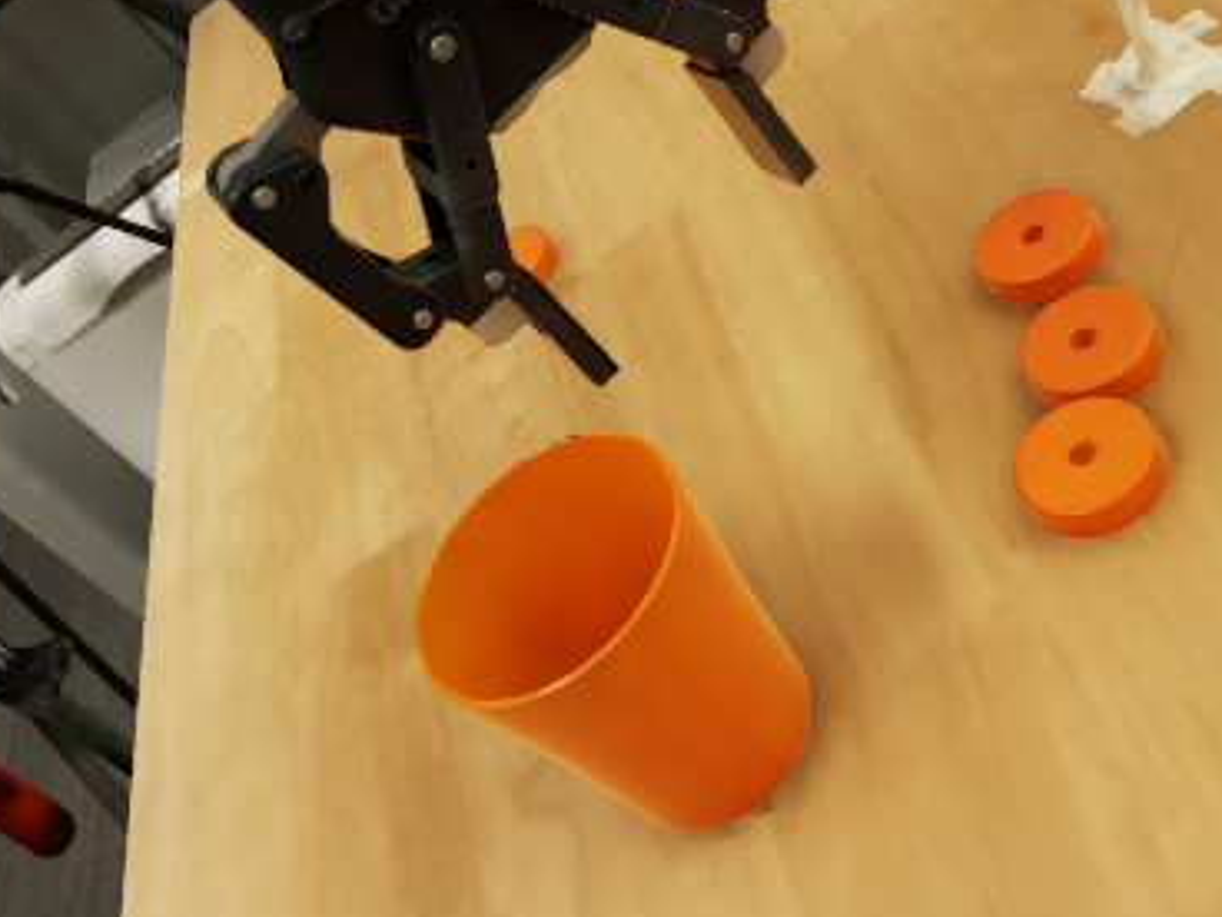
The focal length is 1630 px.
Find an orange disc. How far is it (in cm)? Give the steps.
Location: (1060, 254)
Endpoints: (981, 275), (1098, 217)
Size in the image = √((1098 − 981)² + (275 − 217)²) = 131 px
Physical size ≈ 3.6 cm
Distance = focal length × physical size ÷ size in the image = 1630 × 3.6 ÷ 131 = 44.8 cm
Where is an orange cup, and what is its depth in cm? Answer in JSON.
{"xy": [645, 619], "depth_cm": 36.2}
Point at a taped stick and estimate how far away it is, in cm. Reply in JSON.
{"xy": [1167, 88], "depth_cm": 49.3}
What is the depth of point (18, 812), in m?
0.749
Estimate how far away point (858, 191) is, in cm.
55.6
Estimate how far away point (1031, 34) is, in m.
0.556
